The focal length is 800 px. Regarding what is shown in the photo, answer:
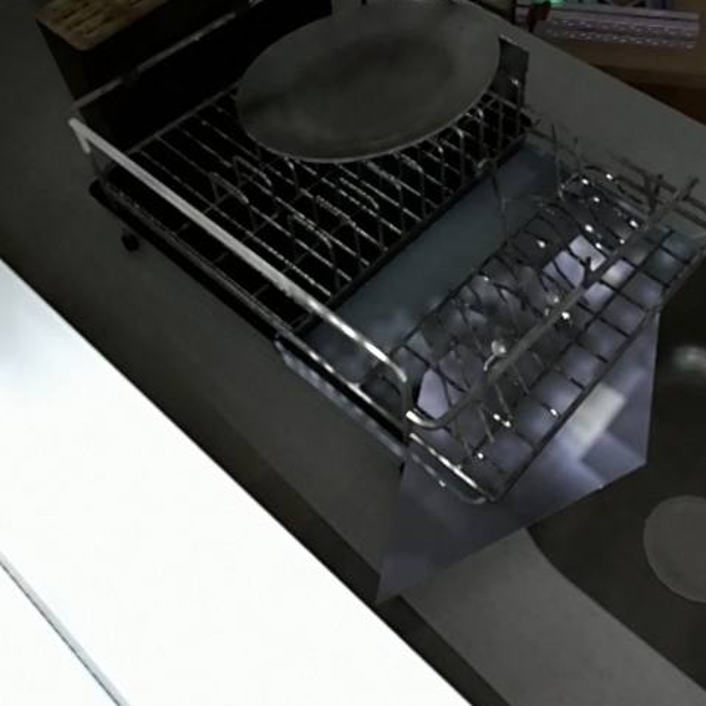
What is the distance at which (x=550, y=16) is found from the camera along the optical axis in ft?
3.673

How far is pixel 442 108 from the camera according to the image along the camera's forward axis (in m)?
0.619

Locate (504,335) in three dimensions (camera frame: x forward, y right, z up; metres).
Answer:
(0.617, 0.120, 0.015)

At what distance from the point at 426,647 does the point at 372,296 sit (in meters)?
0.271

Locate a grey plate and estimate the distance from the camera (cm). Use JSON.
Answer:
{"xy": [363, 75], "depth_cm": 67.9}

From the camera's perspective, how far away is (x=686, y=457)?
0.858 m

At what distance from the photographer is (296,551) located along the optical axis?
44.7 centimetres

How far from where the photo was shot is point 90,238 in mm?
781

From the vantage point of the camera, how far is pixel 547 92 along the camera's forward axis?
0.849 metres

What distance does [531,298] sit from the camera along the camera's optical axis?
24.93 inches

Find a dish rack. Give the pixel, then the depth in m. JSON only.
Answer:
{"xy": [497, 372], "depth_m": 0.548}

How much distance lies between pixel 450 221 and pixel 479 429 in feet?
0.698

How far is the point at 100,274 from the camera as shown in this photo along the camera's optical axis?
0.757m

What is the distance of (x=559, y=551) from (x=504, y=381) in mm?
301

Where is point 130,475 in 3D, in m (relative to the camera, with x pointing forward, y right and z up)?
(0.477, -0.124, -0.067)

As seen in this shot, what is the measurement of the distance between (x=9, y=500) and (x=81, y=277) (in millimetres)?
325

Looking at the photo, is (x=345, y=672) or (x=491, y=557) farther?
(x=491, y=557)
